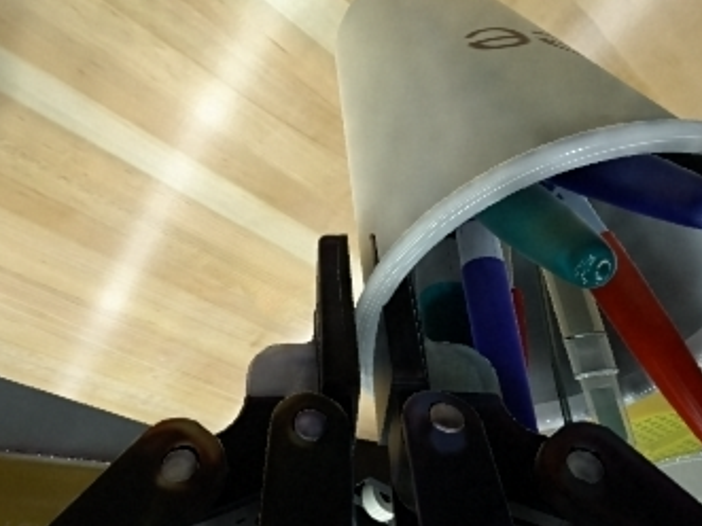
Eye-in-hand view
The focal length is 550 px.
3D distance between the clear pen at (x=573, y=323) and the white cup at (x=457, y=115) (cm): 6.7
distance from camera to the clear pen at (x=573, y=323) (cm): 14.6
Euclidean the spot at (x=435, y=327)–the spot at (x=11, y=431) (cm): 125.6
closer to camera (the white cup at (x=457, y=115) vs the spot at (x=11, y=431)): white cup at (x=457, y=115)
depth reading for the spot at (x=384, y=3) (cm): 16.6
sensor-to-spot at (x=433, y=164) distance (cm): 10.4
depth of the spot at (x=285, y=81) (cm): 30.0
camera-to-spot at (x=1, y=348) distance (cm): 43.1
